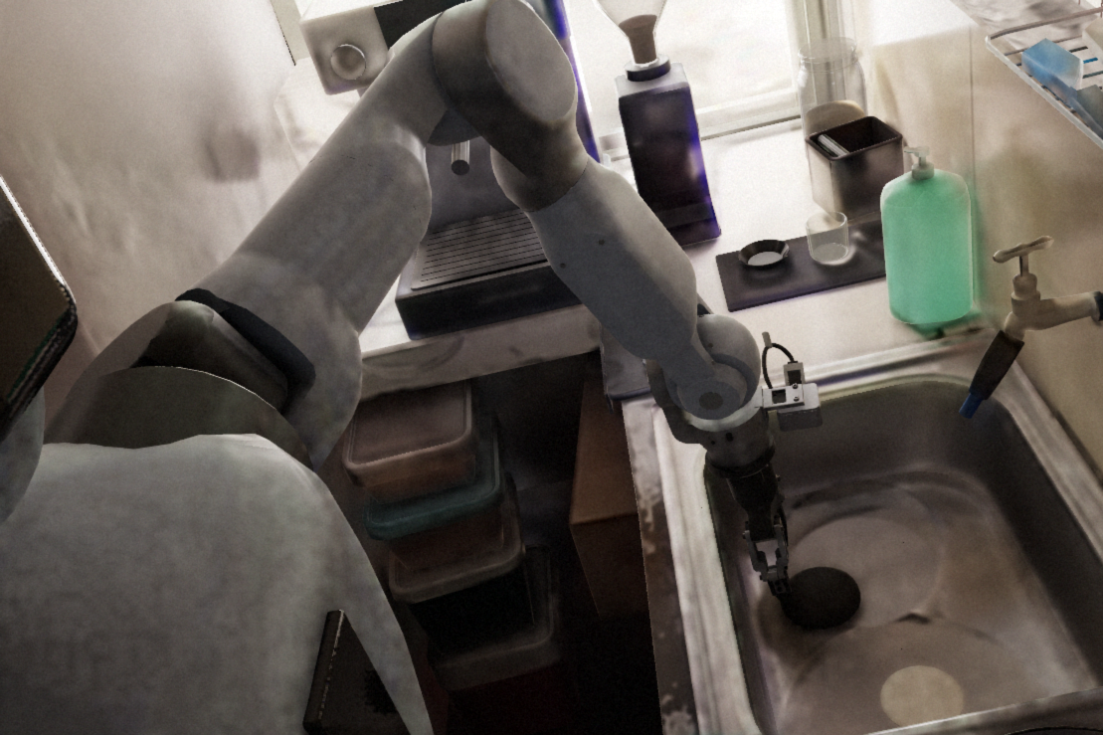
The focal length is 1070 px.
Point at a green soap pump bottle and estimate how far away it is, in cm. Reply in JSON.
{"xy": [915, 216], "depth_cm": 123.6}
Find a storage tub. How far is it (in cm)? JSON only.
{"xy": [443, 590], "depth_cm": 163.3}
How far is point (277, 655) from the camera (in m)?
0.403
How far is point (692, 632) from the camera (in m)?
1.002
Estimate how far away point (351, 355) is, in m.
0.626
